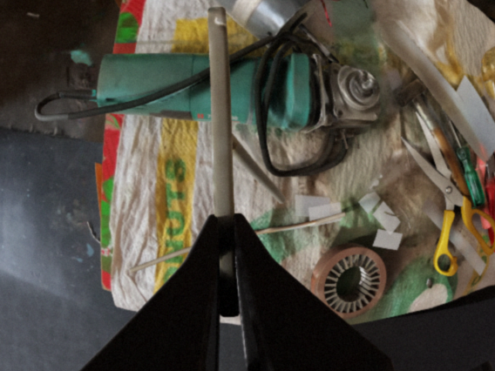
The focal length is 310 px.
Prompt: After a 10 centimeters push forward along its pointing axis, is the end effector still shy of the black power cord at pixel (339, 131)? (Y/N)
Response: Y

Prompt: After a 40 centimeters push forward along its pointing axis, is the end effector still shy of the long white sheet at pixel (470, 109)? (Y/N)
Response: N

Prompt: After a 9 centimeters push forward along its pointing axis, is the end effector still shy of the yellow handled scissors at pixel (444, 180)? (Y/N)
Response: Y

Prompt: After a 50 centimeters push forward along its pointing axis, is the end effector still shy of the grey motor at pixel (257, 10)? (Y/N)
Response: N

Prompt: After a 10 centimeters push forward along its pointing axis, is the end effector still shy of the green angle grinder at pixel (305, 89)? (Y/N)
Response: Y

Prompt: Relative to the gripper, is the green angle grinder at pixel (305, 89) on the left? (Y/N)
Response: N

Prompt: am I lined up on the grey motor at pixel (257, 10) to within 4.3 centimeters
(Y/N)
Response: N

